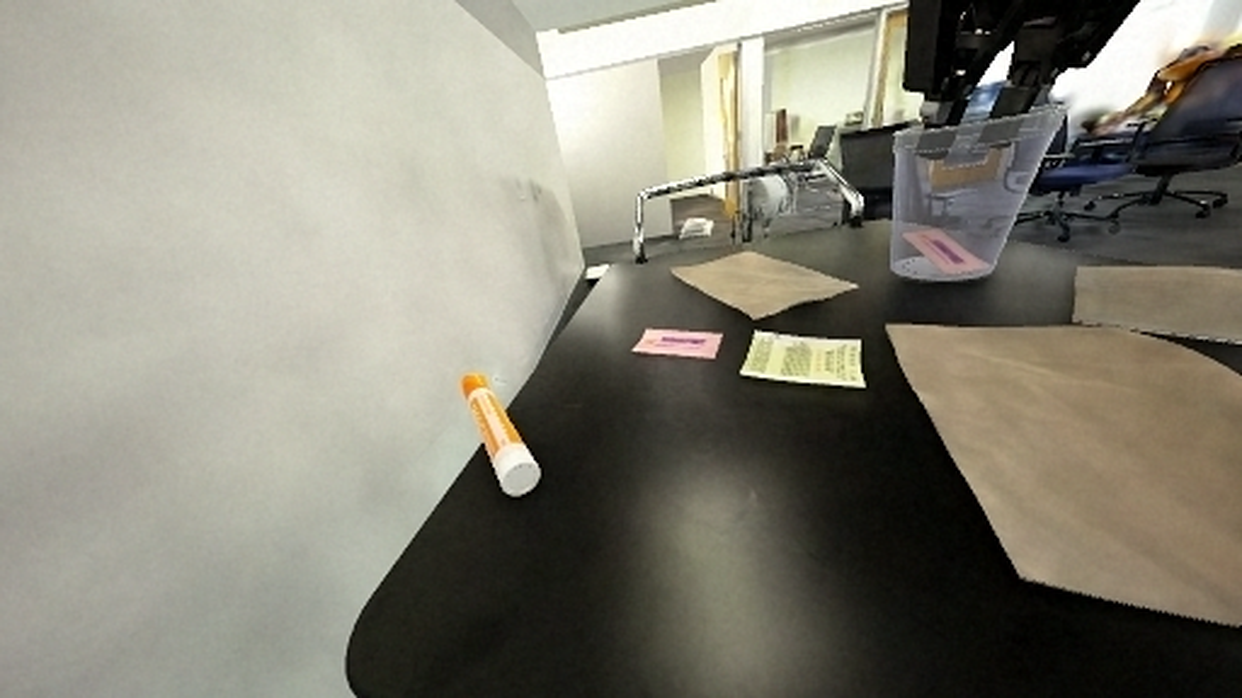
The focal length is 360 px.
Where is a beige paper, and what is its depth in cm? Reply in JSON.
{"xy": [1124, 515], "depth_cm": 11.8}
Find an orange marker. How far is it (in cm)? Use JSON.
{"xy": [508, 459], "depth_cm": 16.9}
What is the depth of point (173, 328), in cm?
57.1
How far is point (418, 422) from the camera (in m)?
1.102
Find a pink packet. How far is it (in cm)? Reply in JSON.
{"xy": [707, 340], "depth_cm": 27.1}
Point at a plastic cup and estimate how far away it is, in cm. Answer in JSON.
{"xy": [949, 190], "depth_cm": 25.5}
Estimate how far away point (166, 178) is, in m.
0.585
